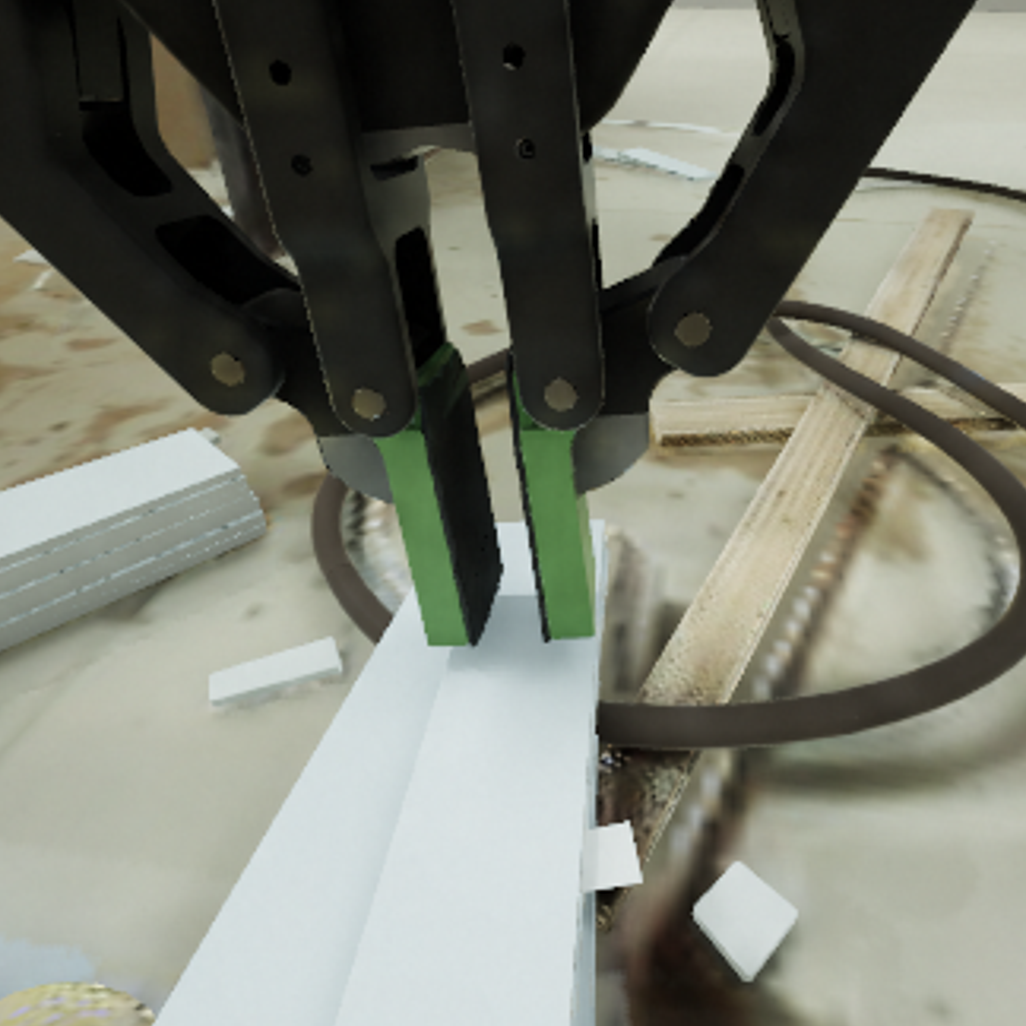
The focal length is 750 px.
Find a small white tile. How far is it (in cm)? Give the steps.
Location: (739, 916)
Opposite edges: (718, 948), (770, 886)
Size in pixels = sqrt((770 - 718)^2 + (948 - 886)^2) = 81 px
Real size: about 1.2 cm
Depth = focal length * real size / size in pixels = 750 * 1.2 / 81 = 11.1 cm
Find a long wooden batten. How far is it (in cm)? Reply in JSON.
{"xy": [812, 460], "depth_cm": 20.2}
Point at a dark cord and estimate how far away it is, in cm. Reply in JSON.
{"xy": [866, 707], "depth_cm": 11.9}
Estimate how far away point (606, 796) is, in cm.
12.2
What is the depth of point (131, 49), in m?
0.102
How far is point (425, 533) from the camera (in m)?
0.117
